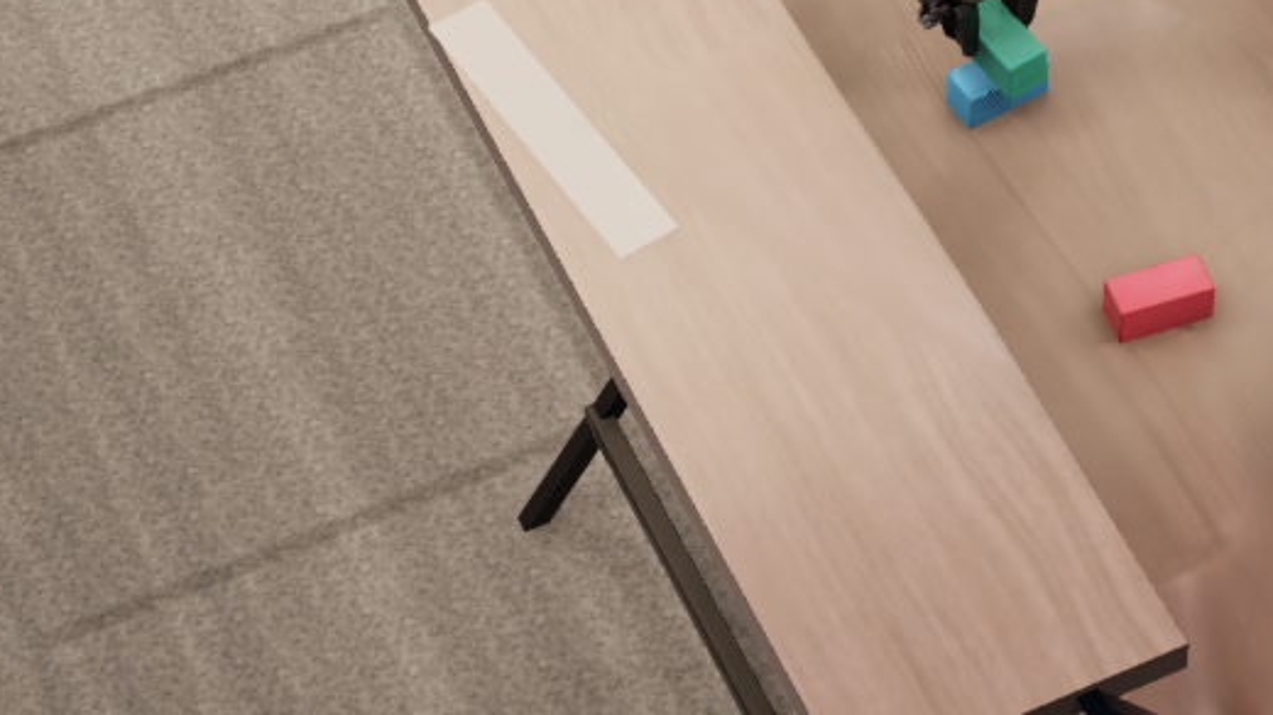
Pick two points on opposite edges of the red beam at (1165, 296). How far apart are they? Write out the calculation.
Physical span ≈ 6.7 cm
Opposite edges: (1104, 314), (1211, 283)
Span in the image = √((1211 − 1104)² + (314 − 283)²) = 111 px
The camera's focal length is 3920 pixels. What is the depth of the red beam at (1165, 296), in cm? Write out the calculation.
Distance = focal length × physical span ÷ span in the image = 3920 × 6.7 ÷ 111 = 236.6 cm
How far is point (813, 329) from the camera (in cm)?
221.1
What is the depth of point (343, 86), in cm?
345.1
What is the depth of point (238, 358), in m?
3.262
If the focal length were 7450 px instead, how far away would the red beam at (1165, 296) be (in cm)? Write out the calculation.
Distance = focal length × physical span ÷ span in the image = 7450 × 6.7 ÷ 111 = 449.7 cm
